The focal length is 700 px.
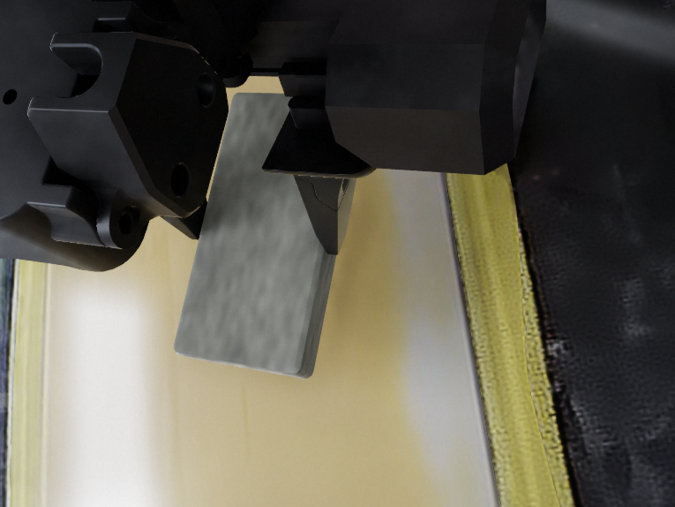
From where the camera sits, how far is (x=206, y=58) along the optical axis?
5.99 inches

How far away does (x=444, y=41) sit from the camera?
0.140 meters

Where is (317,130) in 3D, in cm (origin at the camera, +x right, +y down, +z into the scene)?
(-0.5, -3.2, 18.1)

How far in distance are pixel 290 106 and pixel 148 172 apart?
0.228 feet

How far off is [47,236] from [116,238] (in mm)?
15

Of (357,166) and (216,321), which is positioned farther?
(216,321)

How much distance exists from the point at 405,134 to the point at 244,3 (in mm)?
53

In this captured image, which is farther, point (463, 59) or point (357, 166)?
point (357, 166)

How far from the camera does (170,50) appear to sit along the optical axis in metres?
0.118

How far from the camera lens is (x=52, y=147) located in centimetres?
11.7

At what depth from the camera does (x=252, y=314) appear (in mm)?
244

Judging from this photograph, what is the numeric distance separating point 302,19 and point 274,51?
0.043 ft

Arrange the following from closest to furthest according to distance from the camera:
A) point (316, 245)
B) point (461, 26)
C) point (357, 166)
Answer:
point (461, 26)
point (357, 166)
point (316, 245)

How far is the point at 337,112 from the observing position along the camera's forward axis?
151mm

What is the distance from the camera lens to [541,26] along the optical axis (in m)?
0.173

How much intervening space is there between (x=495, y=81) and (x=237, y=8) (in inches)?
2.57

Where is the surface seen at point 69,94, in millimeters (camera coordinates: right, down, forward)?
(-47, -28, 123)

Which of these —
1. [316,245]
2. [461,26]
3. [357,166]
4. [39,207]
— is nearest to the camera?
[39,207]

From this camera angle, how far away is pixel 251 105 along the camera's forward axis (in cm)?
26.7

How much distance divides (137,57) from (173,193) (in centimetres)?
2.4

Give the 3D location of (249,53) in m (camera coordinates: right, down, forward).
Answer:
(-0.022, -0.050, 0.177)

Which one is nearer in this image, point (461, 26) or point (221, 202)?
point (461, 26)

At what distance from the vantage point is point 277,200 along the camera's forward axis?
0.253 metres
